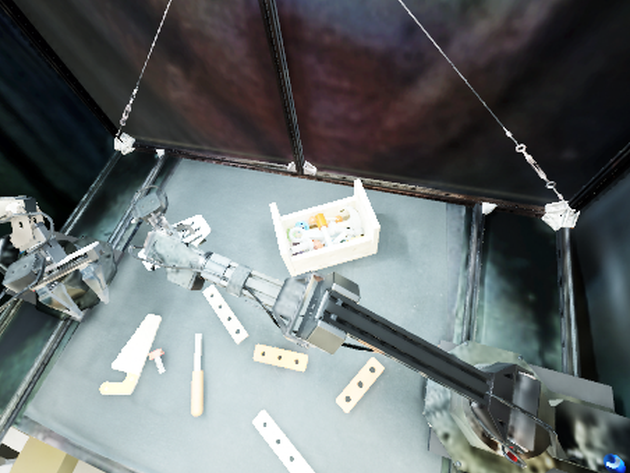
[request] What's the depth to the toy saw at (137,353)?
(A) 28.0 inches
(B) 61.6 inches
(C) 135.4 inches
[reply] (A) 28.0 inches
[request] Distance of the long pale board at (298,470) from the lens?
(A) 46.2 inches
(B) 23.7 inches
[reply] (B) 23.7 inches
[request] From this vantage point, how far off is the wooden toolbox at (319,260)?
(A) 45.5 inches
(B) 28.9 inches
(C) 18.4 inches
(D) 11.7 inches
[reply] (B) 28.9 inches
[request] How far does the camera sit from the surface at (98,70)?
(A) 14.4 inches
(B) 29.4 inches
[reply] (B) 29.4 inches
